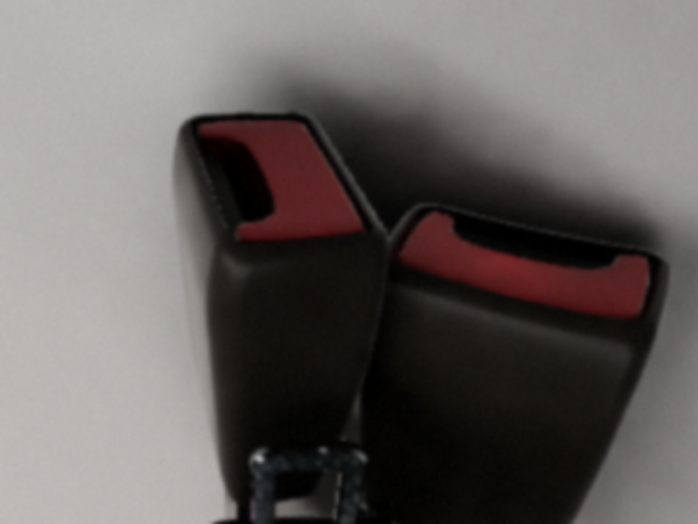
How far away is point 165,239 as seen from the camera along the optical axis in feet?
0.634

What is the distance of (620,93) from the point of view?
5.63 inches

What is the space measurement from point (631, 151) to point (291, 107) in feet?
0.225

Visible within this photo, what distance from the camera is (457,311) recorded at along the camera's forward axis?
0.133 metres

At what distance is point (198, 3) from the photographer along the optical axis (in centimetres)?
16.5

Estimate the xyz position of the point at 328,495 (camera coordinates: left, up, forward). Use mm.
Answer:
(6, -67, 207)

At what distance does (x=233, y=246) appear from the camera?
0.380 ft

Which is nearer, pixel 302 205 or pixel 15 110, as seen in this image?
pixel 302 205

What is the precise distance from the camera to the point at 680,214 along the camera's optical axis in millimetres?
147

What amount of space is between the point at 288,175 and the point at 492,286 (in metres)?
0.041

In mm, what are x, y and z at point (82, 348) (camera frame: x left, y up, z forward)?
(83, -27, 222)

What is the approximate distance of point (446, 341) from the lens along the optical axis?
0.447 feet

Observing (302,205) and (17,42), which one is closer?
(302,205)

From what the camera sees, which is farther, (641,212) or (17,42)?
(17,42)

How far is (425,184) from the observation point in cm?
16.2

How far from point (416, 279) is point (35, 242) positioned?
5.09 inches

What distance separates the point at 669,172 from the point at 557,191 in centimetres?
1.9
